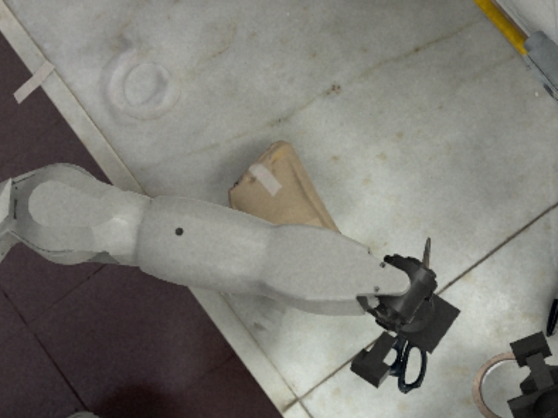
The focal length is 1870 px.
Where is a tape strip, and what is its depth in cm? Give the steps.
Position in the image: (20, 95)
Opposite edges: (16, 99), (51, 63)
Apparent size = sqrt((51 - 16)^2 + (99 - 63)^2) = 50 px
True size ≈ 7.3 cm
Depth = focal length * true size / apparent size = 1870 * 7.3 / 50 = 273.0 cm
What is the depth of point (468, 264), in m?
2.529
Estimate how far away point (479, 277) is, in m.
2.521
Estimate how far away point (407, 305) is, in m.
2.185
